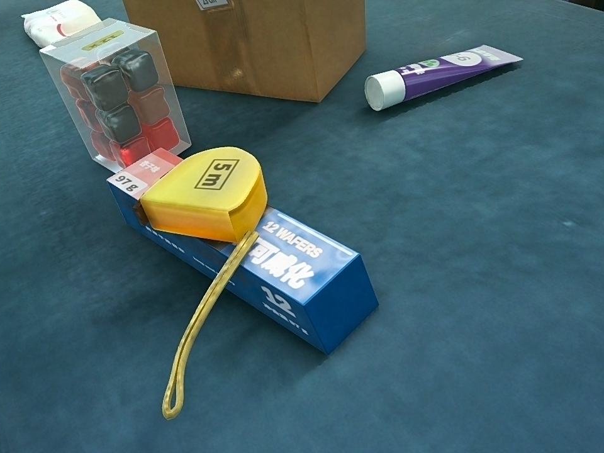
In camera coordinates, the clear plastic box at (121, 97) has a depth of 429 millimeters.
The z-distance from the camera to the toothpaste tube at (426, 73) is 494 millimeters.
The Euclidean distance from the biscuit box at (309, 287) to the toothpaste tube at (426, 73) measures 294 millimeters.
From the viewpoint of this photo, the yellow tape measure at (192, 206) is 315 millimeters away.
From the lens, the biscuit box at (309, 287) is about 295 millimeters away.
Measured from the camera, the spot at pixel (367, 81) is 499 millimeters away.
